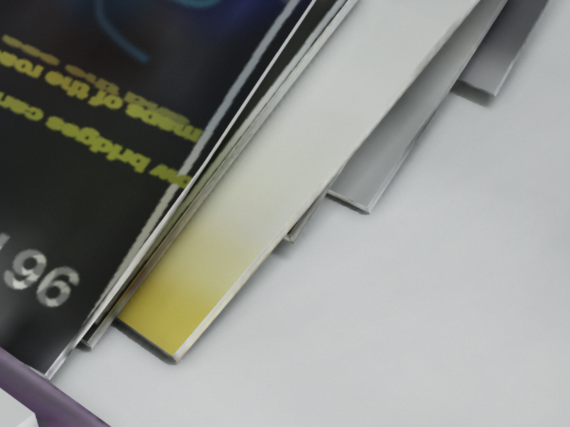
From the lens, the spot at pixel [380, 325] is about 74.6 cm away.
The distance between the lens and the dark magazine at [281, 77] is 75.8 cm.
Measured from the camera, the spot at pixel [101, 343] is 74.4 cm away.
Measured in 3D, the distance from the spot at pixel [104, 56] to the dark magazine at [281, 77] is 5.5 cm.
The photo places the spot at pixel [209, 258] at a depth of 74.5 cm.
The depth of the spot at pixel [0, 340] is 73.1 cm.
